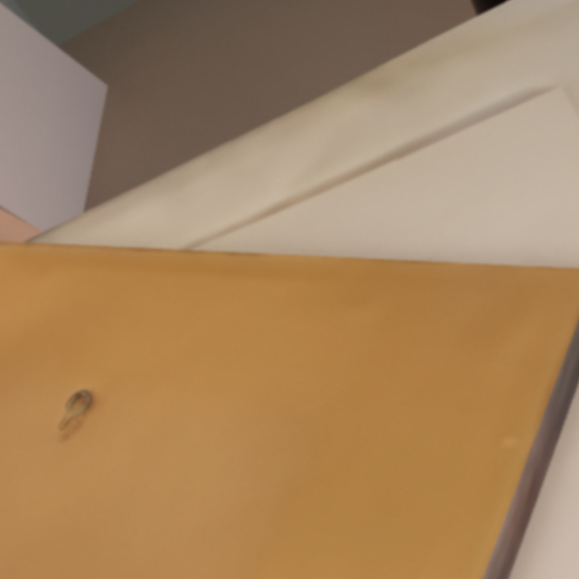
> Say which is more distant from the camera: the point at [69, 274] or the point at [421, 307]. Return JSON.
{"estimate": "point at [69, 274]"}
> Looking at this photo, is the point at [118, 347] farther from the camera than the point at [356, 418]? Return JSON.
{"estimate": true}
> Which one is closer up, the point at [58, 347] or the point at [93, 567]? Return JSON.
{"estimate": "point at [93, 567]"}
> distance camera the point at [558, 433]
[inches] Round it. Return JSON.
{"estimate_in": 7}
> Could you work out the distance between the point at [93, 567] and the point at [58, 347] in inches? Round it. Return JSON.
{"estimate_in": 3}
> Measure the point at [421, 307] to the point at [118, 347], straight line. [inches] Round it. Return JSON.
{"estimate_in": 4}
